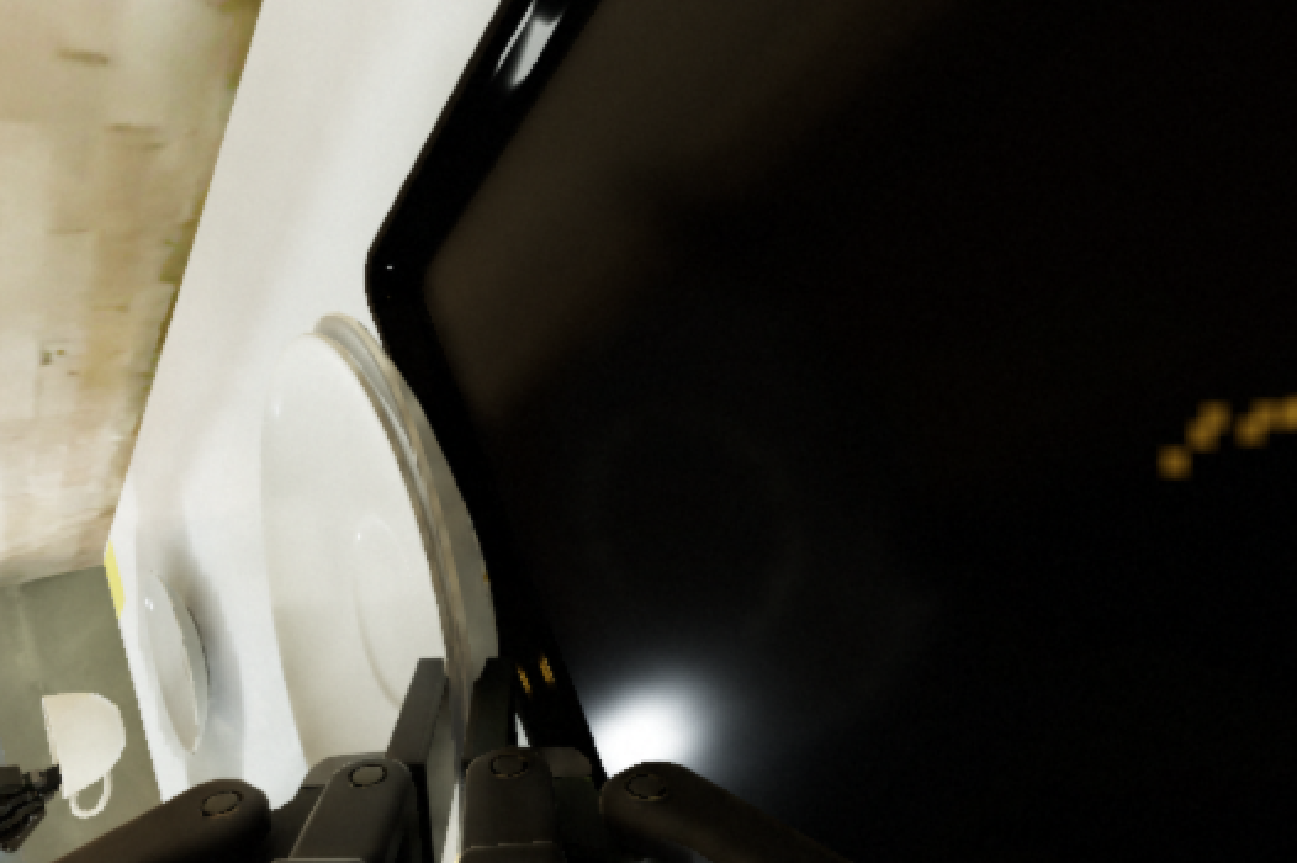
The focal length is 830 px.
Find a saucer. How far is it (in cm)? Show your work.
Pixel: (166, 612)
Edges: (158, 574), (199, 739)
Size in the image = sqrt((199 - 158)^2 + (739 - 574)^2) = 170 px
Physical size: about 14.3 cm
Depth = focal length * physical size / size in the image = 830 * 14.3 / 170 = 69.8 cm
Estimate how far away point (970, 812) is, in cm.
15.8
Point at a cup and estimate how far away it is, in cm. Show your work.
Pixel: (70, 723)
Edges: (78, 693), (101, 808)
Size in the image = sqrt((101 - 78)^2 + (808 - 693)^2) = 117 px
Physical size: about 12.5 cm
Depth = focal length * physical size / size in the image = 830 * 12.5 / 117 = 88.7 cm
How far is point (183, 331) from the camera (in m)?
0.575
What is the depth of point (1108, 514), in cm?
13.1
